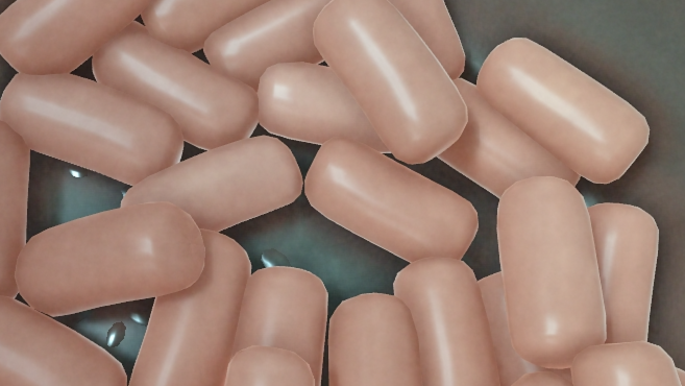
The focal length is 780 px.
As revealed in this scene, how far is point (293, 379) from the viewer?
13.9 cm

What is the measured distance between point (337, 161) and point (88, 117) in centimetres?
5.4

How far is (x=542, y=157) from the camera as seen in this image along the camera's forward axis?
174 mm

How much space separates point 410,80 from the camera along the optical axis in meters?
0.160

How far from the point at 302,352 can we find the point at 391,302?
21 mm

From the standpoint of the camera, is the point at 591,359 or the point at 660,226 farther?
the point at 660,226

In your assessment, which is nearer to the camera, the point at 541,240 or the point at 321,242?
the point at 541,240

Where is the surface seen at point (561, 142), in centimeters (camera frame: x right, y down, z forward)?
(4.7, -1.1, 17.0)

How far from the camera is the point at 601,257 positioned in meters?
0.164

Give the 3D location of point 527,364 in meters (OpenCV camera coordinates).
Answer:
(0.038, 0.035, 0.160)

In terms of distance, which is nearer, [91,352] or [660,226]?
[91,352]

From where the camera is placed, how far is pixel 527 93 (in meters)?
0.171

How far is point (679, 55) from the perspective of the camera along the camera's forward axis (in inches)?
6.52

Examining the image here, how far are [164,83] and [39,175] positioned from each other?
0.122ft

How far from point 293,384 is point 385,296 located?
32mm

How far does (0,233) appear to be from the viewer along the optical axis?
0.158 meters

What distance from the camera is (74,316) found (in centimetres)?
16.9
